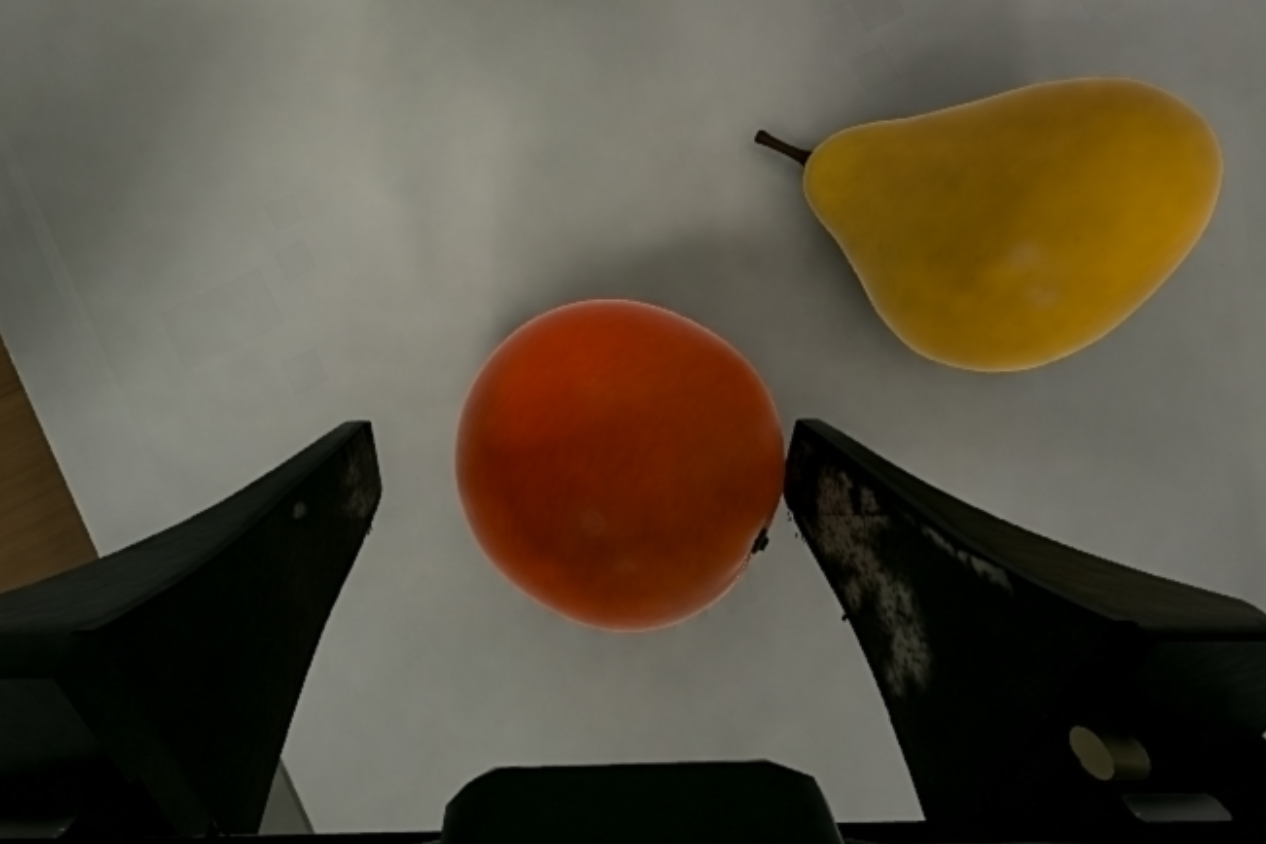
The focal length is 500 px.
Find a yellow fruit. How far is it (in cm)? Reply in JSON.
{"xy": [1060, 201], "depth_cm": 10.2}
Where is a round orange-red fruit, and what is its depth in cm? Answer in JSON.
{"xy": [652, 438], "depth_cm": 8.7}
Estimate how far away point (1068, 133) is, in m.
0.103
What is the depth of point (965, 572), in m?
0.070
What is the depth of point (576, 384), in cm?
9.3
